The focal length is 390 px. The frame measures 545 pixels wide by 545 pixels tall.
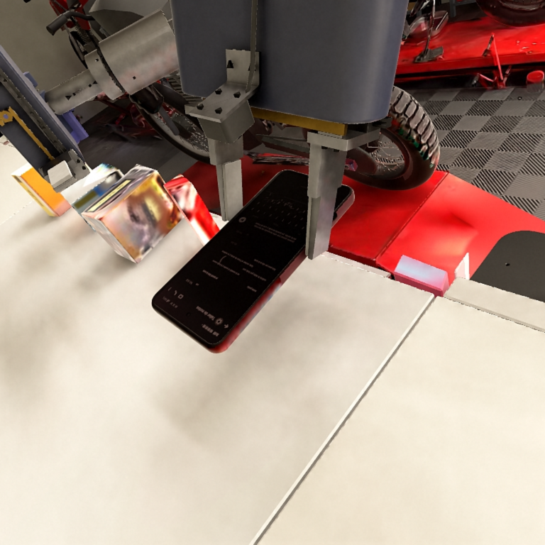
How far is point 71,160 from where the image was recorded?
35.5 centimetres

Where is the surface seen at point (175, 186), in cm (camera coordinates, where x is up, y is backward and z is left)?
(9.5, -42.8, 10.6)

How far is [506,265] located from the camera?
1120 mm

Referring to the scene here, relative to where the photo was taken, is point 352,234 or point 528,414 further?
point 352,234

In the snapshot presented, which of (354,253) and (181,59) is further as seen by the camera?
(354,253)

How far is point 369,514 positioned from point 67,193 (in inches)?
25.48

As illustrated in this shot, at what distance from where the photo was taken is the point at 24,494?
0.34 metres

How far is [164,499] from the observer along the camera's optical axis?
28.4 centimetres

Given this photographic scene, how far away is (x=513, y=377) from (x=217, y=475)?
0.696 ft

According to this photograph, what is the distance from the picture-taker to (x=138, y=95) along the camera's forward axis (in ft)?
6.21

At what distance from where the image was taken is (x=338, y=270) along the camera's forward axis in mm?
375

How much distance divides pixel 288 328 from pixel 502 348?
16.5 centimetres

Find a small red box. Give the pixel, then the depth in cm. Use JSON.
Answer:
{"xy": [174, 189], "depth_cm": 42.3}

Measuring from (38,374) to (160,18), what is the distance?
1.516ft

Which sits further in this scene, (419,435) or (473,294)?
(473,294)

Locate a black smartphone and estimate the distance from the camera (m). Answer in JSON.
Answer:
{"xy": [253, 250], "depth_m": 0.296}

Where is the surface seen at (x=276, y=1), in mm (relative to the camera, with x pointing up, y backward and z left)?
(138, -199, -2)

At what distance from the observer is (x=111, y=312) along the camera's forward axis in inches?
18.70

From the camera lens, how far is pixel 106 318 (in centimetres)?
47.1
